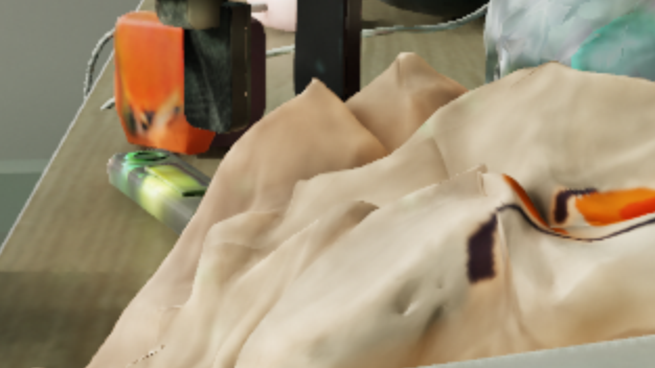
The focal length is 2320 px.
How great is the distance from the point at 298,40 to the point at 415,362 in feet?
0.56

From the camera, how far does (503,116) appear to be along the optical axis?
582mm

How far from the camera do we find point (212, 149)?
92.1cm

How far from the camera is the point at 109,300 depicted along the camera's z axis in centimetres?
70.7

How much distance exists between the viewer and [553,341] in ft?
1.75

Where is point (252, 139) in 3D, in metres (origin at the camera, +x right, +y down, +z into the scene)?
(-0.020, -0.012, 0.612)

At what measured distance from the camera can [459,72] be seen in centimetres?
107.9

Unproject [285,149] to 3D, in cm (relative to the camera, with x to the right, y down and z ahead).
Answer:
(-1.1, -0.9, 61.2)

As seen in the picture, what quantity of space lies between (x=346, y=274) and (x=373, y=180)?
2.08 inches

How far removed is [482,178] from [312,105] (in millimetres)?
88

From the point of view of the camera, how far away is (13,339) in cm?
66.8

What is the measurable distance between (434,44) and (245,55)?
522mm

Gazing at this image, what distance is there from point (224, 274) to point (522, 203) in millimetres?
86

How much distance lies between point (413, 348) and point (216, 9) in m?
0.15

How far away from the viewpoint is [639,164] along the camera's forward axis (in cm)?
56.2

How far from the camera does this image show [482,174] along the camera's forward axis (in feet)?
1.77

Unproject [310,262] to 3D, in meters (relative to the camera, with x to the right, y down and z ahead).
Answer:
(-0.004, 0.019, 0.557)

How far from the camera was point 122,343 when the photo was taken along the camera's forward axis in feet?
1.99
